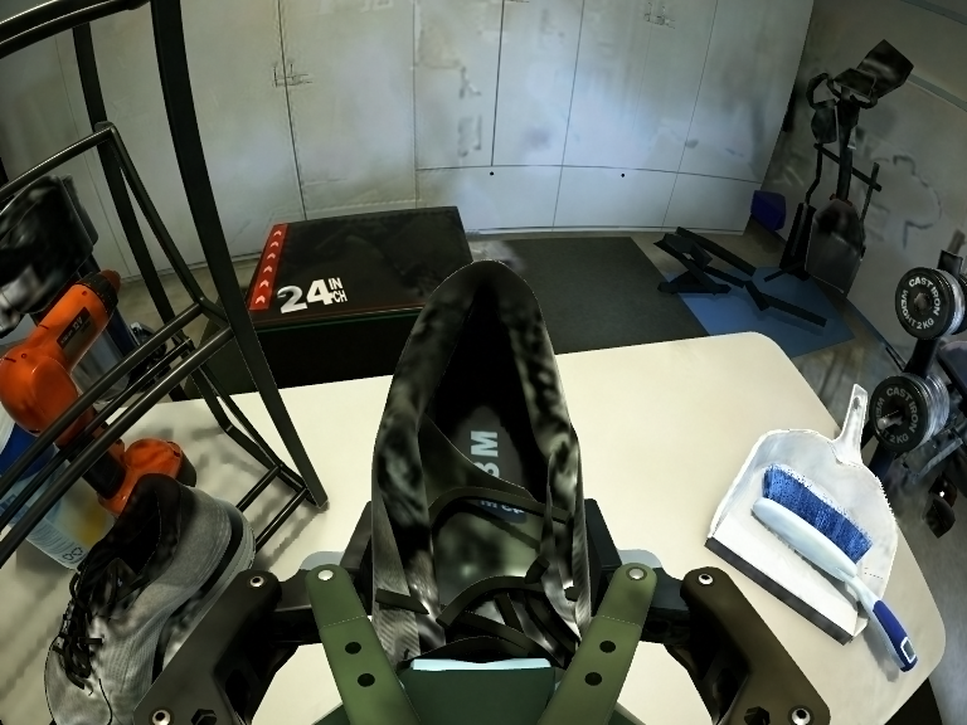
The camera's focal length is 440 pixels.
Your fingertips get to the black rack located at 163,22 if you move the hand 13.6cm to the left, 20.5cm up and 1.2cm forward.
